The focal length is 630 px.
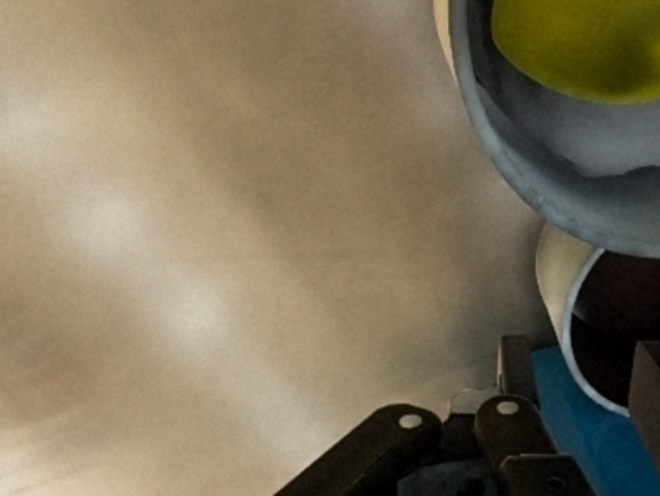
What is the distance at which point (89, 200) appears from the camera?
0.794ft

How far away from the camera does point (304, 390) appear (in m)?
0.267

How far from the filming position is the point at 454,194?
23.1 cm

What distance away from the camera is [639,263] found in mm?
228

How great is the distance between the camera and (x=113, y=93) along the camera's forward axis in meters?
0.228

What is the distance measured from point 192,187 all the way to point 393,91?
78mm

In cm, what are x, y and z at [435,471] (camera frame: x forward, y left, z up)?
(10.9, -2.0, -4.0)

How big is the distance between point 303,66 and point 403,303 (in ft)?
0.313

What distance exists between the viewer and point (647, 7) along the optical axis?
0.277 ft

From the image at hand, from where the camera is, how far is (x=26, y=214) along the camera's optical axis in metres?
0.245

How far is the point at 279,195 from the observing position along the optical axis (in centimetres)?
23.7

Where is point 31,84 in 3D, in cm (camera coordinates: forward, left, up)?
(22.9, 8.9, 5.1)

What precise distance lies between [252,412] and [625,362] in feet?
0.505

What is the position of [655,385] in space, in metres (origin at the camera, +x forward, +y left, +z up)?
(0.131, -0.076, -0.032)

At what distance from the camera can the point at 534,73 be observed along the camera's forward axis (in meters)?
0.102
